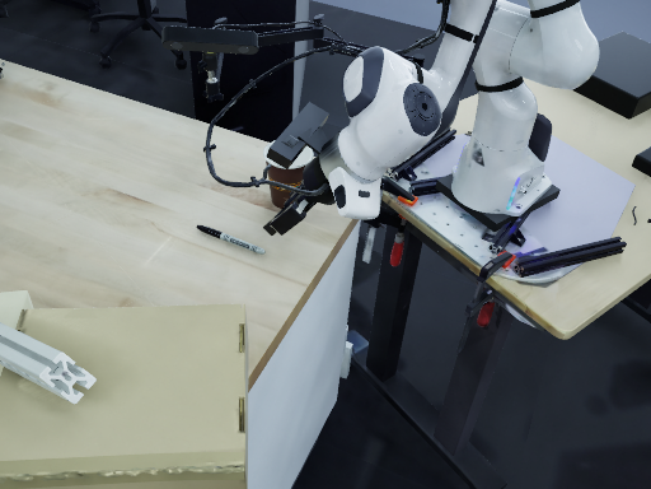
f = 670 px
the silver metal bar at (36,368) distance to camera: 0.78 m
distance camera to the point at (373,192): 0.97 m
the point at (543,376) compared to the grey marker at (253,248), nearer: the grey marker at (253,248)
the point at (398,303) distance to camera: 1.70 m
